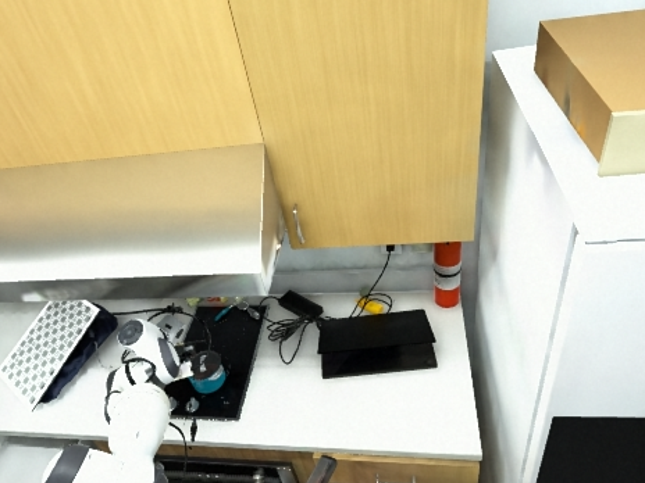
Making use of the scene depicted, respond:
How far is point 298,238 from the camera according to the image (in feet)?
4.07

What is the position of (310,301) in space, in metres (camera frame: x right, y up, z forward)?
(-0.045, -0.221, 1.768)

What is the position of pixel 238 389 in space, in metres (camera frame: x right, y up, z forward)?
(-0.272, -0.477, 1.538)

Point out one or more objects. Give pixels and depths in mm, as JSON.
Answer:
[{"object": "laptop", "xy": [373, 336], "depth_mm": 1528}, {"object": "black power adapter", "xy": [312, 310], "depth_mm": 1734}, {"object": "flat panel", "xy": [64, 324], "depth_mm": 1792}, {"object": "cardboard box", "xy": [640, 64], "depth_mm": 800}]

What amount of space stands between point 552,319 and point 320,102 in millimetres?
593

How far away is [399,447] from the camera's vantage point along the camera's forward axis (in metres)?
1.31

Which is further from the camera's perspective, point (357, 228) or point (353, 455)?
point (353, 455)

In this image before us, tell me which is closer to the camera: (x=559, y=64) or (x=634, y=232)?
(x=634, y=232)

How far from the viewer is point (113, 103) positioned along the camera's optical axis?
105.9 centimetres

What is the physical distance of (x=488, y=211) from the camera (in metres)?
1.38

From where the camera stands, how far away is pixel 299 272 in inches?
70.58

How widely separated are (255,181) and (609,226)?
66.7 centimetres

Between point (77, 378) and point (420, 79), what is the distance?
1.51 meters

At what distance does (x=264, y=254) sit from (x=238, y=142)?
260 millimetres

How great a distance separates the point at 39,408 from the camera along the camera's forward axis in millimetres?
1598

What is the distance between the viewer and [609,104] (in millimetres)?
708

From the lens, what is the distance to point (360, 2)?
2.902 ft
